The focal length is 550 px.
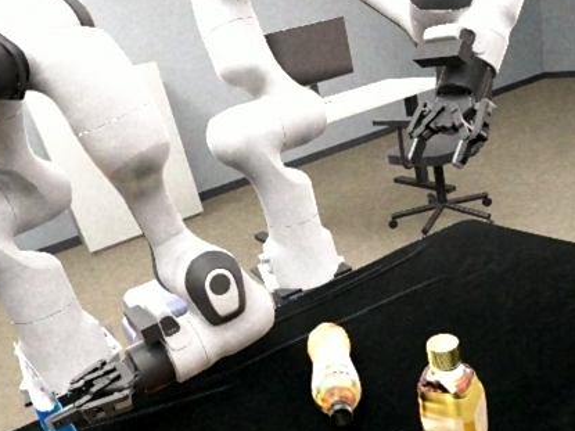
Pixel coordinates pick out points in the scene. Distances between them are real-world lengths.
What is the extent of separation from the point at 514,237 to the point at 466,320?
338 mm

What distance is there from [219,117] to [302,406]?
549 mm

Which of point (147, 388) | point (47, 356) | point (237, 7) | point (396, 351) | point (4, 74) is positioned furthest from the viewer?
point (237, 7)

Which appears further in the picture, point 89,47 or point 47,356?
point 47,356

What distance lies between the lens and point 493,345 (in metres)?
0.811

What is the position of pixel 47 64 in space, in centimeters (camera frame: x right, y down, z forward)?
(-28.1, -17.6, 69.7)

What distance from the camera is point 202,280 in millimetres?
786

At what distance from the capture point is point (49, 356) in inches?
39.09

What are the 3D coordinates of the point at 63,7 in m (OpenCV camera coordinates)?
(-0.288, -0.266, 0.768)

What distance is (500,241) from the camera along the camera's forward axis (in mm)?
1141

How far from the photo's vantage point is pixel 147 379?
77.7 cm

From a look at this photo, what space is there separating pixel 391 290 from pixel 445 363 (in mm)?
566

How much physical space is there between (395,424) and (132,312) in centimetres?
40.7

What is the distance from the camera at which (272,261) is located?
1165 mm

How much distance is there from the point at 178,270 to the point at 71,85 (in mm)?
281

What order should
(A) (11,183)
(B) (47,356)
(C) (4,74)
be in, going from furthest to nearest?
(B) (47,356) → (A) (11,183) → (C) (4,74)

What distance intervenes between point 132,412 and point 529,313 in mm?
666

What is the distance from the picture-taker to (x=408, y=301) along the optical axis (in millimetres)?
1002

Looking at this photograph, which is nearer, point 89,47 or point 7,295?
point 89,47

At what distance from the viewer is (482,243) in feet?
3.793

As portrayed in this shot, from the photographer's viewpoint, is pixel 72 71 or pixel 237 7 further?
pixel 237 7

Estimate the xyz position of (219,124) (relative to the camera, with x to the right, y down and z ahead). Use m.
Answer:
(-0.121, -0.164, 1.038)

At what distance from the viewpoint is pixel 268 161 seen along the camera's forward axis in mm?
1066
